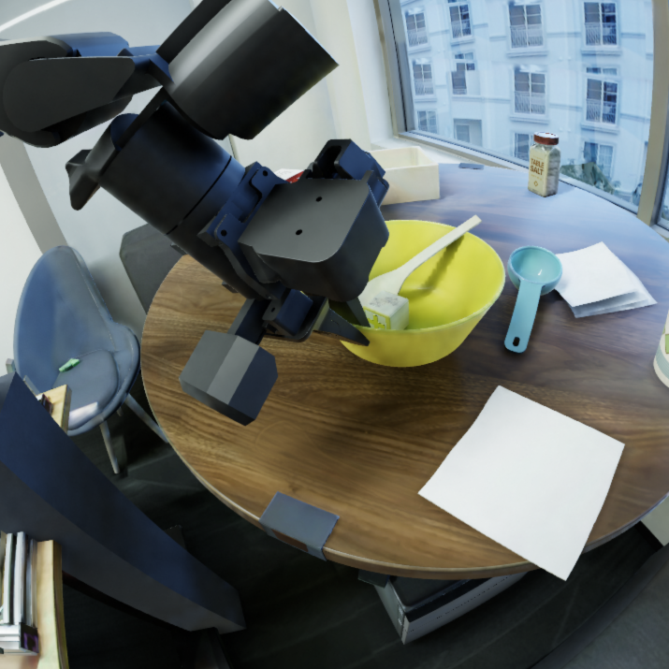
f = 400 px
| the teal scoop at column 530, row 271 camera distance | 42.1 centimetres |
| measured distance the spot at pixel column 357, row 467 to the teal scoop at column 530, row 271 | 30.0 centimetres |
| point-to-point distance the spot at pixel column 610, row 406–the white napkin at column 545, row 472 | 9.6 centimetres |
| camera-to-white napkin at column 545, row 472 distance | 25.0 centimetres |
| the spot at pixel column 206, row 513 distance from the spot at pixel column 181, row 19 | 208.7 centimetres |
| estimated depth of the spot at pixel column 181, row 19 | 130.5 centimetres |
